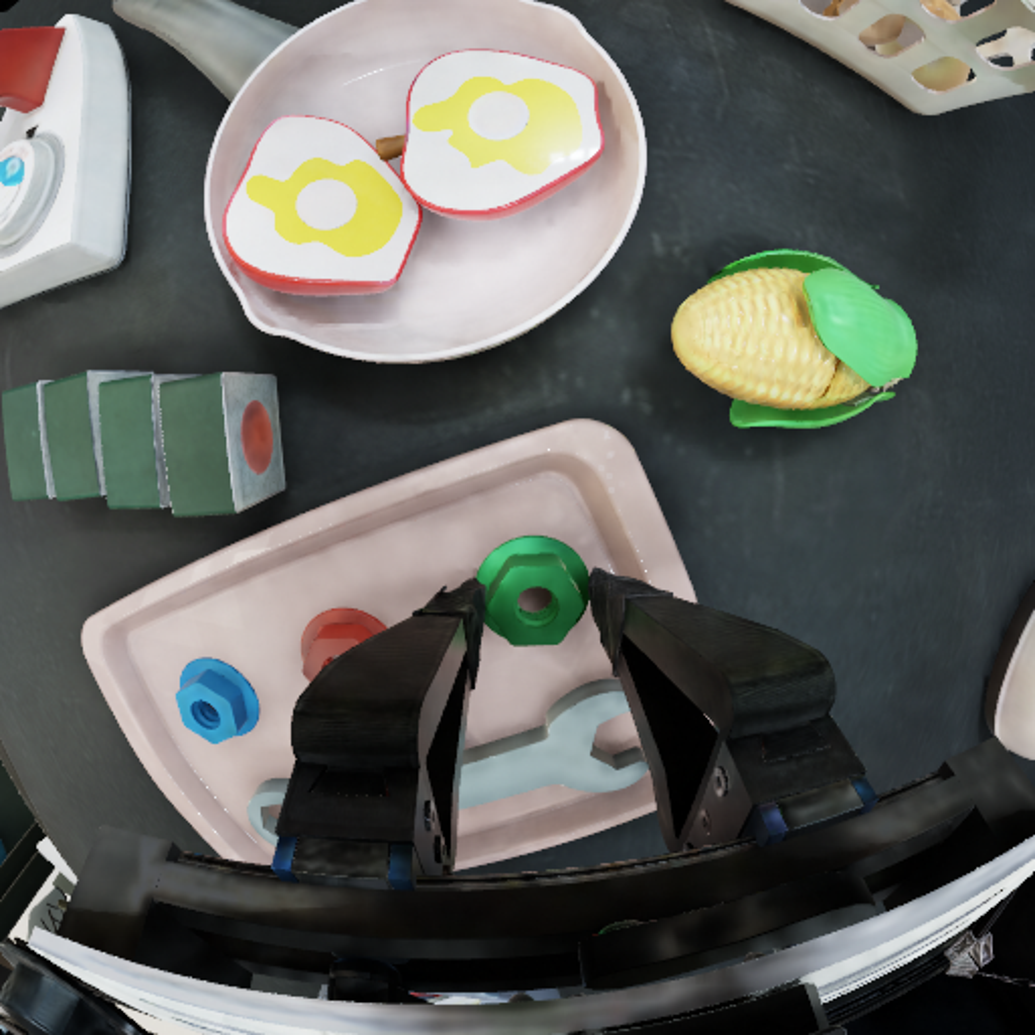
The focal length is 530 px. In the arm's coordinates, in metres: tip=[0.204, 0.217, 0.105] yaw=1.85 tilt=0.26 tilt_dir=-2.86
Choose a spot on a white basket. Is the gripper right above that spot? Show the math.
White basket: at (839, 47)
Where the gripper would land: (529, 569)
Offset right in the picture: about 0.120 m
Offset up in the picture: about 0.188 m
Picture right, in the arm's axes = (cos(yaw), sin(yaw)) = (cos(1.85), sin(1.85)) = (-0.276, 0.961)
Picture up, in the arm's axes = (-sin(yaw), cos(yaw)) = (-0.961, -0.276)
Move = offset right * picture right + offset up * picture up = 0.120 * (-0.276, 0.961) + 0.188 * (-0.961, -0.276) = (-0.214, 0.063) m
New position = tip + move = (0.204, 0.217) + (-0.214, 0.063) = (-0.010, 0.280) m
Length of the move = sqrt((-0.214)^2 + 0.063^2) = 0.223 m
Lined up (within 0.02 m)? 0.223 >= 0.02, so no
